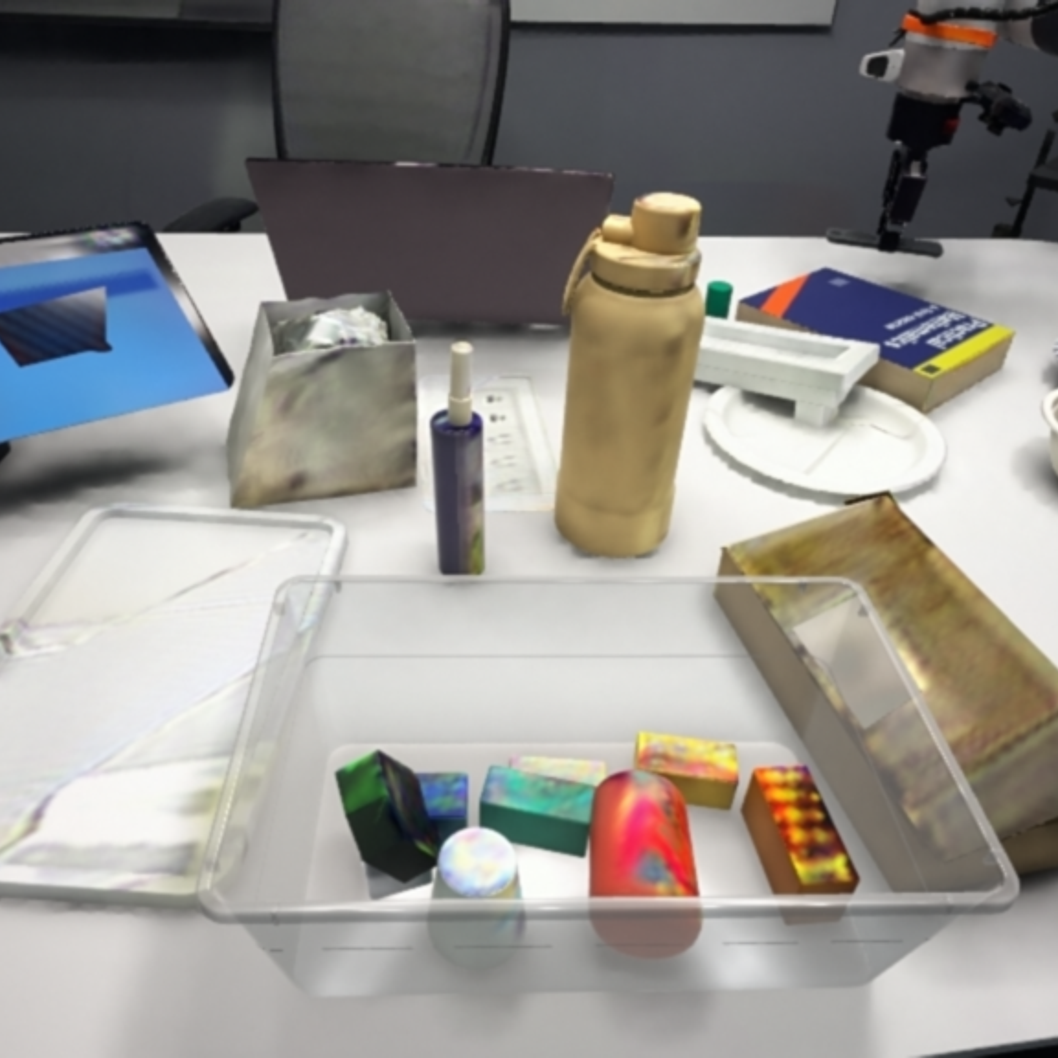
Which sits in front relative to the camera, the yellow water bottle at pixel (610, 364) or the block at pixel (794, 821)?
The block.
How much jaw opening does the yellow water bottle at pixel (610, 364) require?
About 3 inches.
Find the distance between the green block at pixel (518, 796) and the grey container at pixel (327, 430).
About 14 inches.
